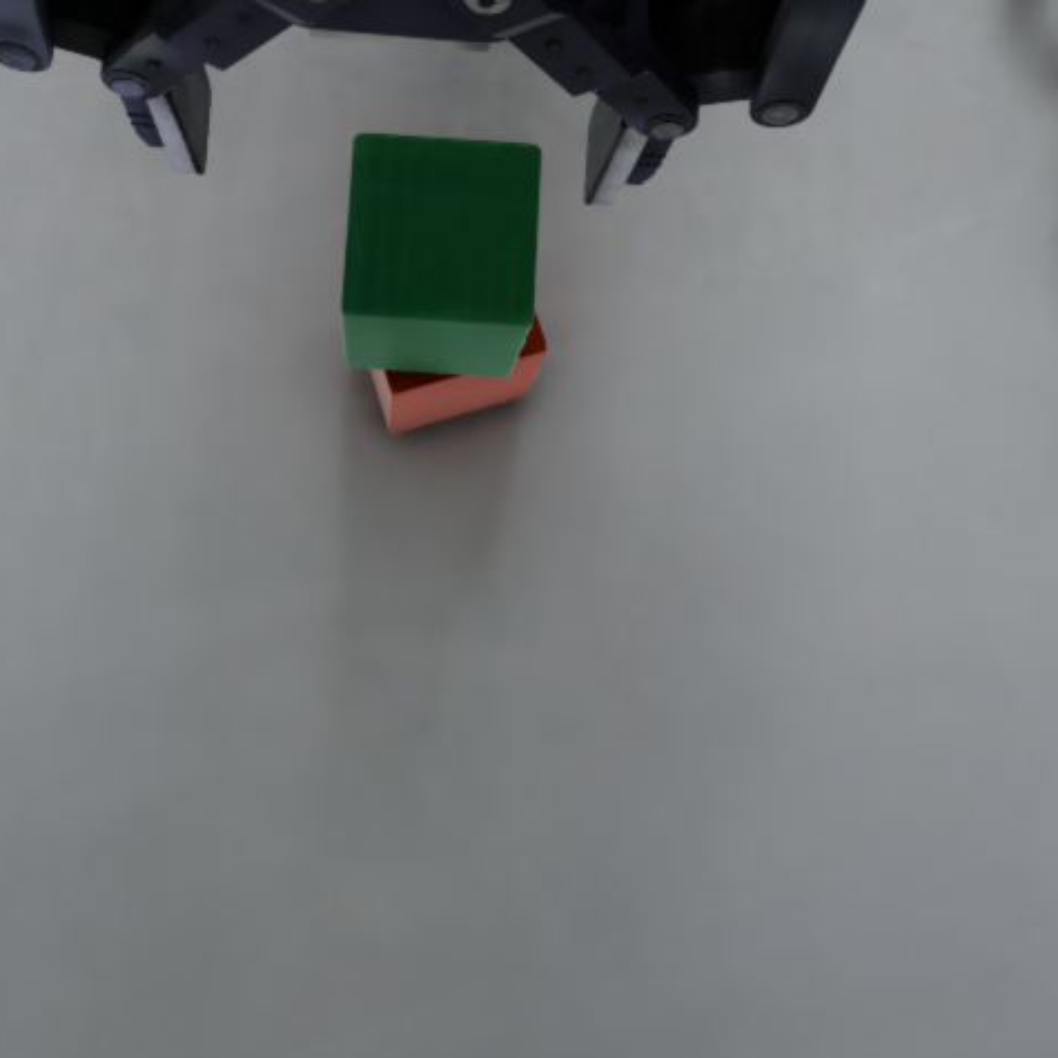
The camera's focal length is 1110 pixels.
I need the width of the green cube at column 435, row 226. Report lengths in centimeters. Roughly is fine. Number only. 5
Depth of the green cube at column 435, row 226 from the viewer (centimeters)? Roughly is fine. Number only. 29
